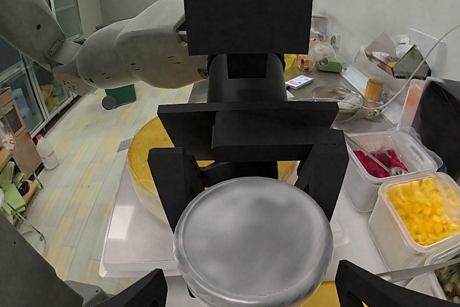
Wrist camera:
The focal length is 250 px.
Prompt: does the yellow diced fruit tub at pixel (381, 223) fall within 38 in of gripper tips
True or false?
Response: true

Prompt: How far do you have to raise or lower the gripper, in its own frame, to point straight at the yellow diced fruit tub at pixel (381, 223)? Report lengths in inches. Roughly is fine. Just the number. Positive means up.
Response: -6

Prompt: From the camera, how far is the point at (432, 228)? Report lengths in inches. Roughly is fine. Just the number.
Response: 13

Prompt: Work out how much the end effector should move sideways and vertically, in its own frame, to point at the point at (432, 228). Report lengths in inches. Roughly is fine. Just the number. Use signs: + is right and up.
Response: [13, -6]

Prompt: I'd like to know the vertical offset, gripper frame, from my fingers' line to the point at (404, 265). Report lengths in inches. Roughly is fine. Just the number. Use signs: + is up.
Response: -8

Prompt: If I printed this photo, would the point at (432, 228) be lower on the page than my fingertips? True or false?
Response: false

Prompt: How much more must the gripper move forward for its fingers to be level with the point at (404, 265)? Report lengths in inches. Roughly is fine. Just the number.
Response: 7

